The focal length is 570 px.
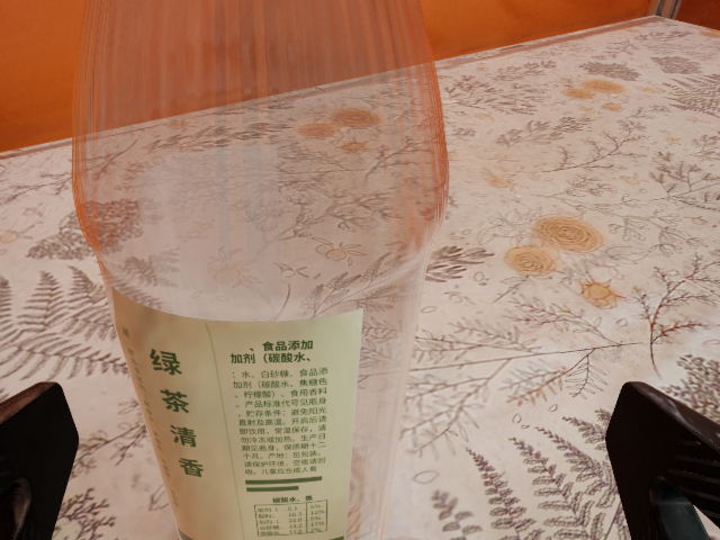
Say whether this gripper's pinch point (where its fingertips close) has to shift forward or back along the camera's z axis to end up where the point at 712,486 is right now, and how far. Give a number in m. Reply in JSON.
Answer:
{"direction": "back", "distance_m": 0.025}

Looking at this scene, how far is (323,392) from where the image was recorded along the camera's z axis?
105 millimetres

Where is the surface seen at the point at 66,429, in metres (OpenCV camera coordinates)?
(-0.048, 0.026, 0.092)

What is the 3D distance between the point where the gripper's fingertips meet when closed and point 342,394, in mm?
11

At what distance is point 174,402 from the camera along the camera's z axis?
0.345 feet

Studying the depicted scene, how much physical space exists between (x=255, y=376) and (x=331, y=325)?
1.8 centimetres

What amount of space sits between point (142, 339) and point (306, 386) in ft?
0.097

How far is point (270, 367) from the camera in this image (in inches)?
3.89

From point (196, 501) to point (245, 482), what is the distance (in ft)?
0.049

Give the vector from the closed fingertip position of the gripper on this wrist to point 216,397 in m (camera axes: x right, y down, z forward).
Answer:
(-0.024, 0.000, 0.009)

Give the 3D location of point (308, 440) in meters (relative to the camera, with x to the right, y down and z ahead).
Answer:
(-0.010, 0.034, 0.113)

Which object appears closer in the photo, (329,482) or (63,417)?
(63,417)

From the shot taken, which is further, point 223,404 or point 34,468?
point 223,404

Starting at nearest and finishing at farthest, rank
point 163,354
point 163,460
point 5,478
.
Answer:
point 5,478 < point 163,354 < point 163,460

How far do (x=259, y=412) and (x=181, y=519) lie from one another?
1.92 inches

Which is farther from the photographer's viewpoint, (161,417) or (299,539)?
(299,539)

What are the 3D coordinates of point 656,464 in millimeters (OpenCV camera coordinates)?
(43, 28, 82)

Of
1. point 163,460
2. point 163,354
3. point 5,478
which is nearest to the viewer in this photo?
point 5,478

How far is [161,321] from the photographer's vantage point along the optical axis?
9.2 centimetres

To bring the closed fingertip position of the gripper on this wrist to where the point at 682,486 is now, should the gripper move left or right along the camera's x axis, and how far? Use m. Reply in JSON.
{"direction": "right", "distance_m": 0.046}

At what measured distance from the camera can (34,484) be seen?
8.3 cm

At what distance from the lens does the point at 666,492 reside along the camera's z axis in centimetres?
8.4

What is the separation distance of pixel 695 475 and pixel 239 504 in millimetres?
91

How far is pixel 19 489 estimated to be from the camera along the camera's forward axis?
3.21 inches

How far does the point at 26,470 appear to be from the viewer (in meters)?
0.081

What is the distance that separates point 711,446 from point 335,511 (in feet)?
0.278

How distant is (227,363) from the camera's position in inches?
3.85
